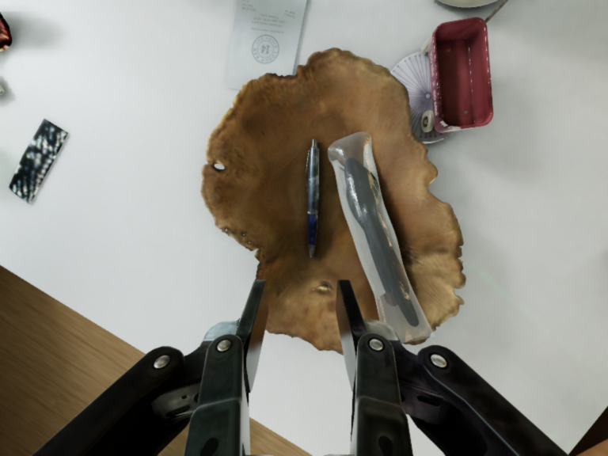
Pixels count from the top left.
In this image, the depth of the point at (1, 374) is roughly 115.6 centimeters.
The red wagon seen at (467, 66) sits 23.3 centimeters from the camera.
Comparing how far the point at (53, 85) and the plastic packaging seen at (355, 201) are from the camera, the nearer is the plastic packaging seen at (355, 201).
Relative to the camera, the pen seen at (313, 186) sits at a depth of 25.7 centimeters.
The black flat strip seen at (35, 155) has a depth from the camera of 29.7 centimeters.
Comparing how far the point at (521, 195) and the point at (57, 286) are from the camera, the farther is the point at (57, 286).
